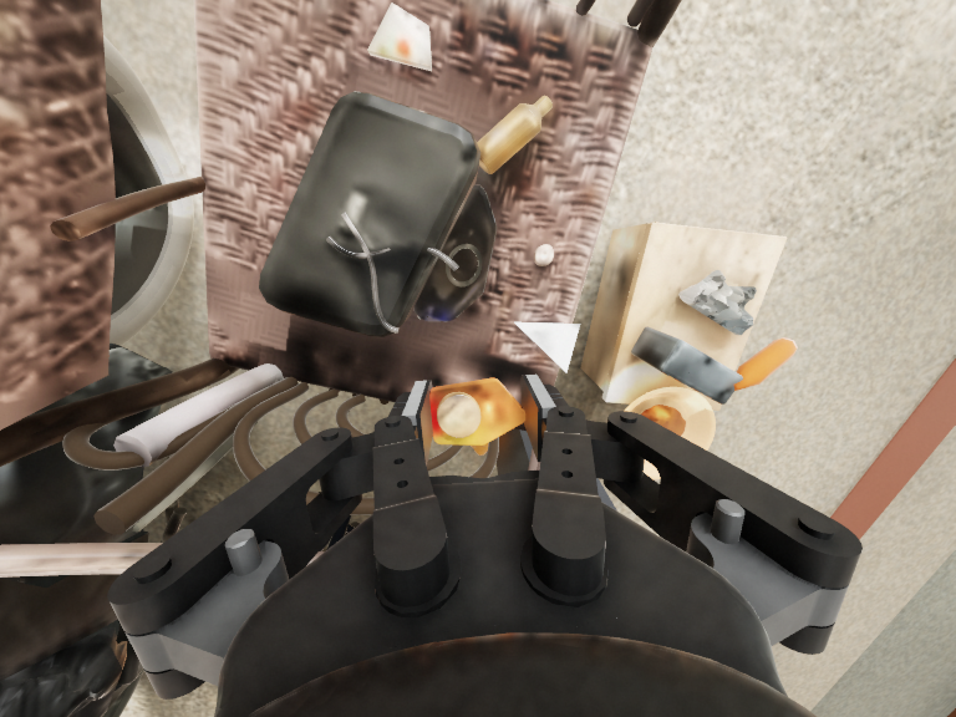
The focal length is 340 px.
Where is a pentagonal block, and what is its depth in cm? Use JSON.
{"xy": [457, 406], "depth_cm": 14.3}
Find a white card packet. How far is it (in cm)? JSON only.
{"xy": [405, 32], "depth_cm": 35.0}
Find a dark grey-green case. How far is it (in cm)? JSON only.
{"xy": [412, 194], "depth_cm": 32.9}
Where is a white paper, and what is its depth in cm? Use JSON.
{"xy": [564, 334], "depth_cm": 45.6}
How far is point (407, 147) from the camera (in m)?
0.32
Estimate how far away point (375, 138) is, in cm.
31.6
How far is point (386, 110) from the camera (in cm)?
30.9
